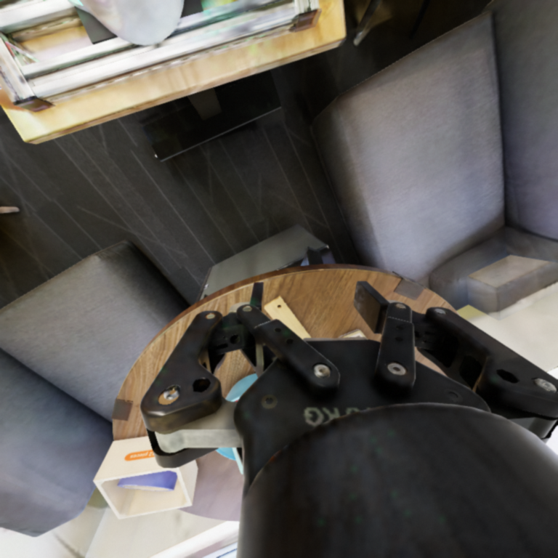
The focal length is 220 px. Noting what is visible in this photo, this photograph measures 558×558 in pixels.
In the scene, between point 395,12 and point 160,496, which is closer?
point 160,496

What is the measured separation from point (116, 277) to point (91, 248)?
47.3cm

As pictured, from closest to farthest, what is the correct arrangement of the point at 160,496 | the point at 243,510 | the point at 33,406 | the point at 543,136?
the point at 243,510, the point at 160,496, the point at 543,136, the point at 33,406

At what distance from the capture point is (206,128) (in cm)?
99.3

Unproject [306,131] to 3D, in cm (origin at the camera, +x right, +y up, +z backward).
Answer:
(14.2, 77.0, -115.6)

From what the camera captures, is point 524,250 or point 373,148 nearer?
point 373,148

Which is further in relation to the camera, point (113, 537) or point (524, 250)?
point (113, 537)

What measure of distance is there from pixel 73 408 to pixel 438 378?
5.333 ft

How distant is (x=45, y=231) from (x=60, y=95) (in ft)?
3.935

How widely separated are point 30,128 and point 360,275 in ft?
2.019

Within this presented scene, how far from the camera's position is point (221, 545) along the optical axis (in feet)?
3.348

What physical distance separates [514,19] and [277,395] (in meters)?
1.339

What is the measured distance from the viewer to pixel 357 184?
3.108 ft

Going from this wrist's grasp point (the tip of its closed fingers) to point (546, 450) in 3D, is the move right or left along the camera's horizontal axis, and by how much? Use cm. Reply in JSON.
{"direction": "right", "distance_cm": 2.4}

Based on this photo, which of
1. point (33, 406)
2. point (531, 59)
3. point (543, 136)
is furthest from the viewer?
point (33, 406)

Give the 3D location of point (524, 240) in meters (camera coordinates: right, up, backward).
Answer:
(1.142, 0.181, -1.033)

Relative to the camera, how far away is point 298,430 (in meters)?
0.062

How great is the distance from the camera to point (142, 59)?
342 mm

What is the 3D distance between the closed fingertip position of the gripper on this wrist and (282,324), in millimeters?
80

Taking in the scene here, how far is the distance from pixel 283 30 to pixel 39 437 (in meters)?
1.630

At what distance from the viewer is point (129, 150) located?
1091 mm

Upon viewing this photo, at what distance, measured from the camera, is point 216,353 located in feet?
0.381

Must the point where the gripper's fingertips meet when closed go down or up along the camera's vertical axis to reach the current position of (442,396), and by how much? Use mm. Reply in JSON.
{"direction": "down", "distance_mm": 31}

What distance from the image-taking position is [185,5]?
325 millimetres

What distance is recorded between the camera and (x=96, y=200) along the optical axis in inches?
45.45

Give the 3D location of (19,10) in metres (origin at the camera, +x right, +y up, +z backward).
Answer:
(-0.359, 0.372, -0.307)

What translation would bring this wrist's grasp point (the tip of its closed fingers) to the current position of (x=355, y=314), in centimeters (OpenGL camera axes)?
(10.5, -5.2, -19.5)
